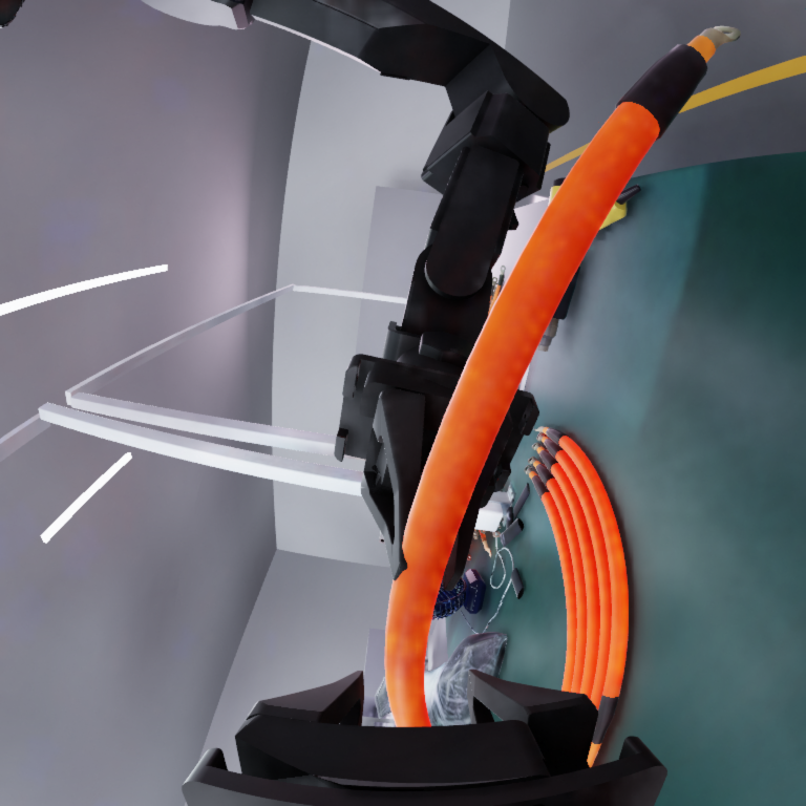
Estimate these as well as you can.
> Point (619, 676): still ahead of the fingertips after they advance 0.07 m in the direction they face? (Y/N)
Y
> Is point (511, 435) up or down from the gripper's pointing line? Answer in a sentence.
To aim directly at point (511, 435), the end effector must shift, in its own frame, up.
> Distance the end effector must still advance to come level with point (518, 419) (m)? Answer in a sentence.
Along where the gripper points, the separation between its tips and point (518, 419) is 0.055 m.
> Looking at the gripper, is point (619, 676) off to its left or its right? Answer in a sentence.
Measured against the claw, point (619, 676) lies right.
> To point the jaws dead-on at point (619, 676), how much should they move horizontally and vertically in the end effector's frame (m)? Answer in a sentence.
To center point (619, 676) on the tool axis, the gripper moves 0.200 m to the right and 0.121 m down.
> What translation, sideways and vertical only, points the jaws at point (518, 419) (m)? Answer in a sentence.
Aligning the claw with point (518, 419) in the gripper frame takes 0.058 m to the right and 0.119 m up.
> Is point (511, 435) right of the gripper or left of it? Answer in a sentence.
To grasp point (511, 435), the jaws have to slide right.
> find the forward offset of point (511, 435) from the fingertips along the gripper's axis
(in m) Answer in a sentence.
Ignoring sideways offset, point (511, 435) is ahead of the fingertips along the tool axis by 0.062 m.
